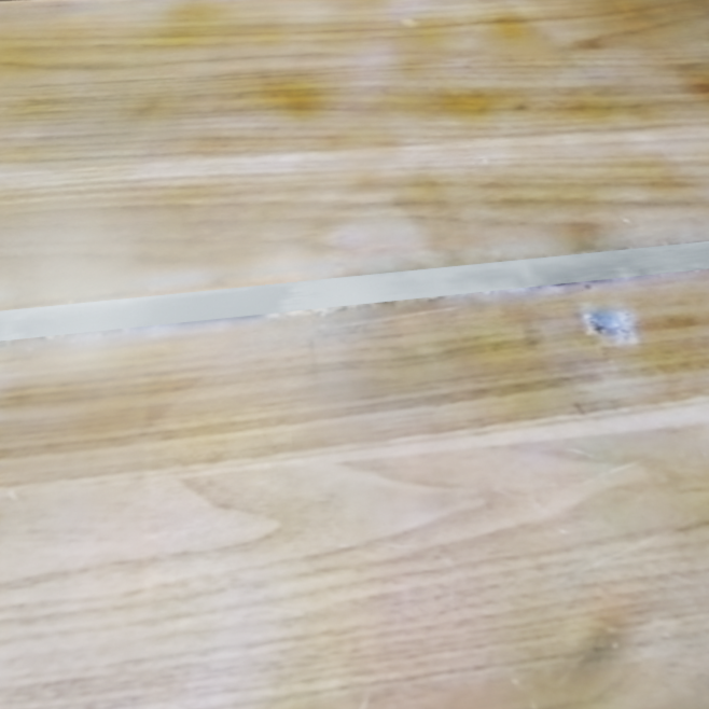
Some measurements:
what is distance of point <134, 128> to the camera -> About 42.3 cm from the camera.
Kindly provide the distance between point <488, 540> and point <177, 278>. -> They're about 17.2 cm apart.
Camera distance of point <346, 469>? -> Roughly 29.7 cm from the viewpoint.
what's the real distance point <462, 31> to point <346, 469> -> Somewhere around 30.0 cm.
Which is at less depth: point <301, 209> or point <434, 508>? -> Going with point <434, 508>.
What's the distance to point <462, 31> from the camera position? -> Maybe 47.8 cm.
